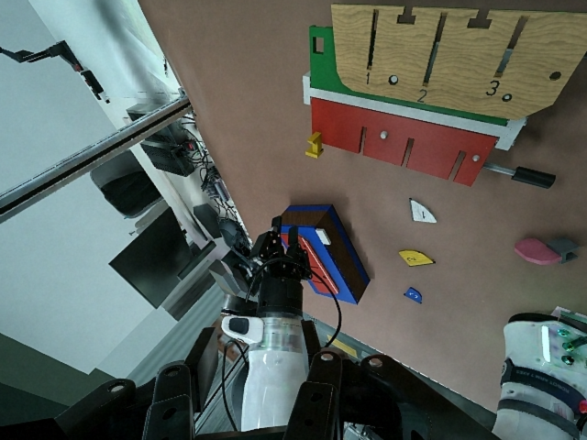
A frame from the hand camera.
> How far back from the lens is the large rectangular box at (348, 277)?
Looks like 83.0 cm.
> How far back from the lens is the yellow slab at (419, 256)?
Looks like 70.7 cm.
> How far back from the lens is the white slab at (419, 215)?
Looks like 62.0 cm.
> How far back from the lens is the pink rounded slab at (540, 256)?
Looks like 47.9 cm.
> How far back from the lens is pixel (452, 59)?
Looks like 32.0 cm.
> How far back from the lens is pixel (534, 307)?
Looks like 61.7 cm.
